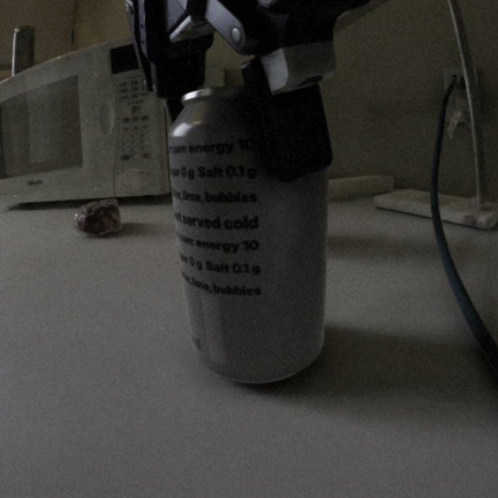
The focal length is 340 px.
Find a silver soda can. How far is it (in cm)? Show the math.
Pixel: (254, 312)
Edges: (176, 239), (327, 227)
Size in the image = √((327 − 176)² + (239 − 227)²) = 151 px
Real size ≈ 5.9 cm
Distance = focal length × real size ÷ size in the image = 340 × 5.9 ÷ 151 = 13.3 cm
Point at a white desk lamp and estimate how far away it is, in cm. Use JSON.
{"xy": [487, 218], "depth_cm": 35.4}
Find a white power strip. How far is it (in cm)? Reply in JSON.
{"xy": [378, 183], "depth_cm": 59.9}
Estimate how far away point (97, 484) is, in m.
0.084
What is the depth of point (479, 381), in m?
0.129
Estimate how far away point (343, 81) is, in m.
0.665
